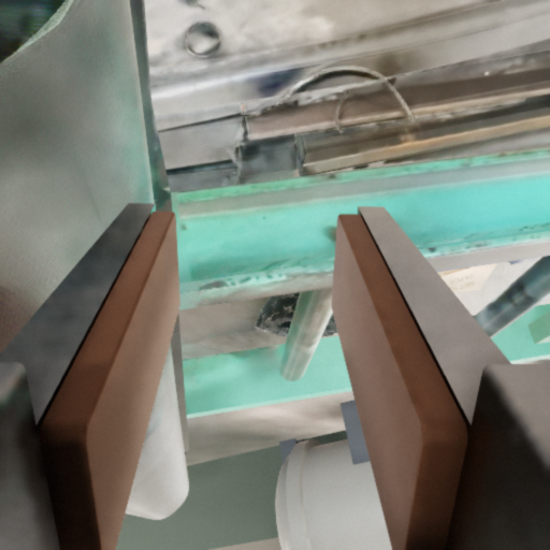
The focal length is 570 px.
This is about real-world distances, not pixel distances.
Operator: Any idea how far the spot at pixel column 350, row 186 is from the spot at pixel column 489, row 510? Tell me briefly.
Robot: 21 inches or so.
Operator: Can you estimate how far the spot at pixel column 303, row 271 is from the spot at pixel column 252, row 366? Answer in a sentence.
Robot: I'd say 22 inches.
Operator: Compute the depth of the spot at pixel column 322, row 239 in camera coordinates. Answer in a sentence.
Robot: That's 21 inches.
Operator: What's the straight distance from the spot at pixel column 9, row 9 over to the spot at pixel column 216, row 28? Tell me briefly.
Robot: About 45 inches.
